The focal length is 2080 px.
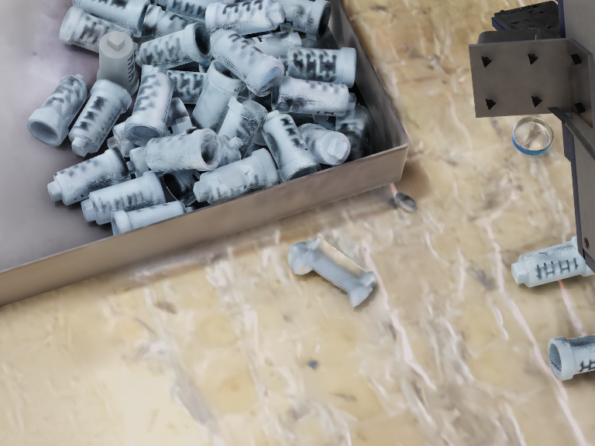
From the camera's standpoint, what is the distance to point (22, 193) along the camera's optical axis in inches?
34.22

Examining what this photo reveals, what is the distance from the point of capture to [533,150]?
35.12 inches

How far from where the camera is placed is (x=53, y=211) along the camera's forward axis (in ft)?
2.839

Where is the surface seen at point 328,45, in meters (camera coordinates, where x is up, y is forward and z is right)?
(0.077, 0.901, 0.014)

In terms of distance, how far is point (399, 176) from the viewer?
882 millimetres

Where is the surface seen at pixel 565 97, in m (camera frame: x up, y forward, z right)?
(0.043, 0.720, 0.093)

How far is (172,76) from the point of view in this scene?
885mm

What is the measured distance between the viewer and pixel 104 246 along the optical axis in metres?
0.835

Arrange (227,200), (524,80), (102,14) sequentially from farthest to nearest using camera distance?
(102,14), (227,200), (524,80)

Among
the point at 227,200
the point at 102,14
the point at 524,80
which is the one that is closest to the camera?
the point at 524,80

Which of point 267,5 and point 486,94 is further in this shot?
point 267,5

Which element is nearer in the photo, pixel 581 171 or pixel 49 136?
pixel 581 171

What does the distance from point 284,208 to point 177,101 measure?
65 mm

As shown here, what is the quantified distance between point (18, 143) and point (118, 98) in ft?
0.154

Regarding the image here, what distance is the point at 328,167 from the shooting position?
0.883 m

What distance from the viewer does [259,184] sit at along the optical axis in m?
0.848

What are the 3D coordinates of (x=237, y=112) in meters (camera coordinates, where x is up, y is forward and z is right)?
(0.046, 0.860, -0.025)

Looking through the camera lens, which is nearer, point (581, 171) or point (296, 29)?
point (581, 171)

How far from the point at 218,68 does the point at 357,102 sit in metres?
0.062

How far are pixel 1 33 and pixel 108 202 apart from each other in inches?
4.23

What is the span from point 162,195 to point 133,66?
0.065 meters

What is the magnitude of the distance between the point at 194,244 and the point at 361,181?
0.247ft

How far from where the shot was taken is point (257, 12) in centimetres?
88.1
